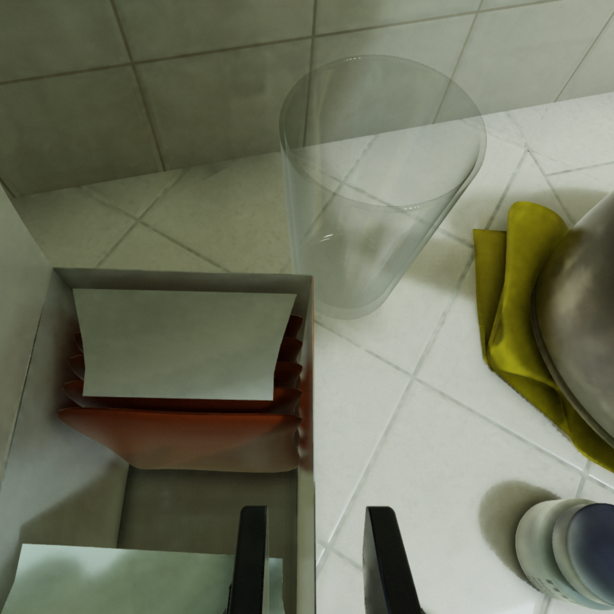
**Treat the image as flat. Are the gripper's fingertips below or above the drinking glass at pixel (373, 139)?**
below

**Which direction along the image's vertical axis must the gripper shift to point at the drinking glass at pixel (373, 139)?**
up

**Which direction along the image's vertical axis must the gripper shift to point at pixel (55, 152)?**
up

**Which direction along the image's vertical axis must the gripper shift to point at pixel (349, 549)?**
down

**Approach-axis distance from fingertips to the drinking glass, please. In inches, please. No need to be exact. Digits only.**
7

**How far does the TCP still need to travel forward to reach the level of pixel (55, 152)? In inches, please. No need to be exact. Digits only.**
9

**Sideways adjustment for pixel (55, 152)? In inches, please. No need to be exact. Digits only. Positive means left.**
6

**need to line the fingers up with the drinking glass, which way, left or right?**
right

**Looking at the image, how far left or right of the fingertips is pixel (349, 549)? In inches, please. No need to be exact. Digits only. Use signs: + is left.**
-1

